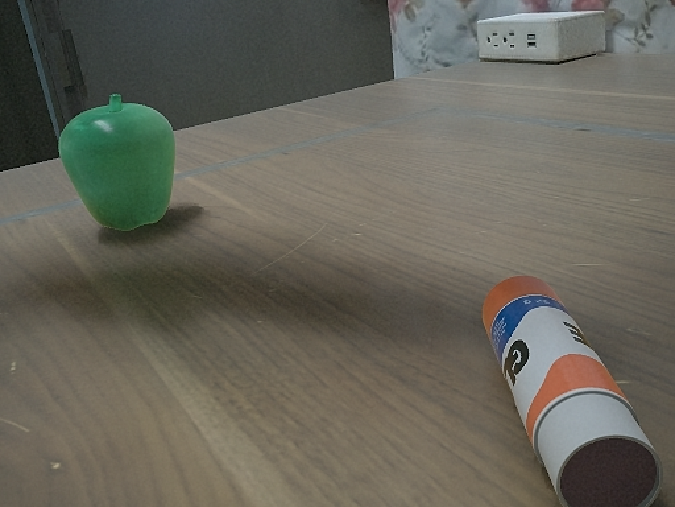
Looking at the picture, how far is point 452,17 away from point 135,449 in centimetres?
87.7

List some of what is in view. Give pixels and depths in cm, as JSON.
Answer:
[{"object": "white power socket box", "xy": [586, 38], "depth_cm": 85.6}, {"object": "glue stick", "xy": [586, 453], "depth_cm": 18.0}]

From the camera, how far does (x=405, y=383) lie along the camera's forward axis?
265 mm

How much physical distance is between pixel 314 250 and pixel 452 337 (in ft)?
0.431

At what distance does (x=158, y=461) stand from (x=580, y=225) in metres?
0.233

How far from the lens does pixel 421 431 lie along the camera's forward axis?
23.7 centimetres

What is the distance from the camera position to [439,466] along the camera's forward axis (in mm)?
219

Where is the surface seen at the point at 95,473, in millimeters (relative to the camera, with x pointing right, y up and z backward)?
(-74, -67, -243)

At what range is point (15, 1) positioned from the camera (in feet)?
5.712

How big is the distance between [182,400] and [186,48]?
1.926 meters

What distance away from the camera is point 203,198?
1.778 ft

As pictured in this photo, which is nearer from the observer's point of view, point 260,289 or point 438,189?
point 260,289

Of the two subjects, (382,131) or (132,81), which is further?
(132,81)

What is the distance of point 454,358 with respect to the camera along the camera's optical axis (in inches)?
10.85

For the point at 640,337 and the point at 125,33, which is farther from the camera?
the point at 125,33

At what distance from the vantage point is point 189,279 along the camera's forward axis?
0.394 m

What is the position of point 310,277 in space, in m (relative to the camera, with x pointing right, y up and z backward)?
(-0.013, -0.011, -0.370)

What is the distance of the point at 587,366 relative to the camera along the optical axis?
0.207m
